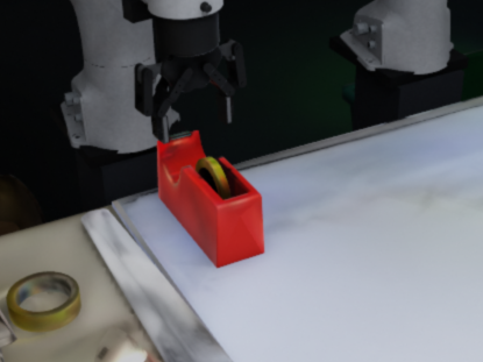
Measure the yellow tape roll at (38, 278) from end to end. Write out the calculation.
Actual span ≈ 8.8 cm
Opposite edges: (8, 307), (80, 295)
Span in pixels = √((80 − 8)² + (307 − 295)²) = 73 px
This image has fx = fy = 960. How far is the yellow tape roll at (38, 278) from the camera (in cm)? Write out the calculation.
Depth = focal length × actual span / span in pixels = 960 × 8.8 / 73 = 115.7 cm
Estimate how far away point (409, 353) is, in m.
1.107
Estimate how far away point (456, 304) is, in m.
1.177
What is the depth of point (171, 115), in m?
1.570
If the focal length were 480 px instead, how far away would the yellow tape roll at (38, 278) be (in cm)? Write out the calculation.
Depth = focal length × actual span / span in pixels = 480 × 8.8 / 73 = 57.9 cm
